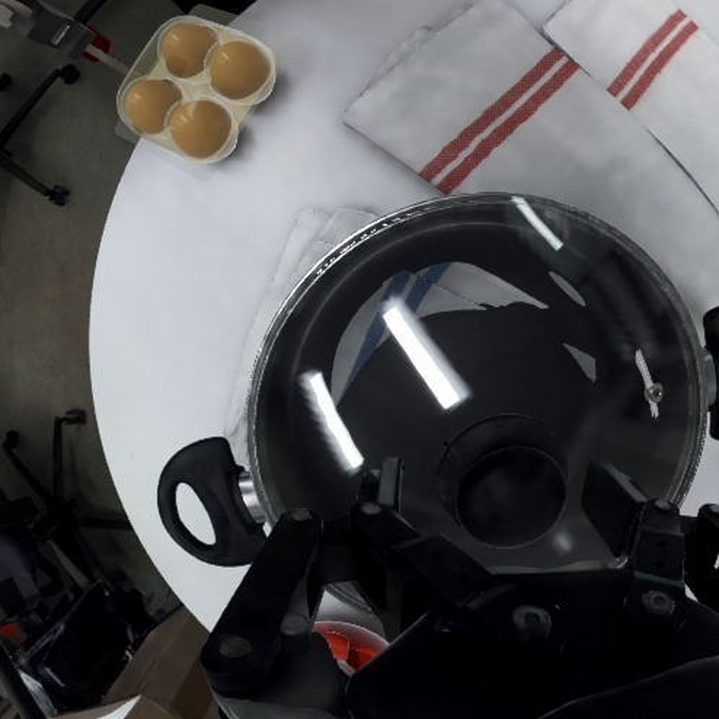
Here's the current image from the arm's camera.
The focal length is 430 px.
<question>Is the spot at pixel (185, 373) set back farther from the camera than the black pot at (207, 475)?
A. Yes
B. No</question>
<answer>A</answer>
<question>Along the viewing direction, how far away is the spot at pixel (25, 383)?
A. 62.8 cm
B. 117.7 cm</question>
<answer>B</answer>
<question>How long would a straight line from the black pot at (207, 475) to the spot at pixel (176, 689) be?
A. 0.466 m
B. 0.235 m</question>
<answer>A</answer>
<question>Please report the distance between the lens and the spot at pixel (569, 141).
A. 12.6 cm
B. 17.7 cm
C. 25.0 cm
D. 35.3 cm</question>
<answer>C</answer>
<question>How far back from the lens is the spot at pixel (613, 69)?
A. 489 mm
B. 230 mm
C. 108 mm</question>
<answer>B</answer>
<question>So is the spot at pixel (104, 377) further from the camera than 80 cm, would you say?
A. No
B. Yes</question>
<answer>A</answer>
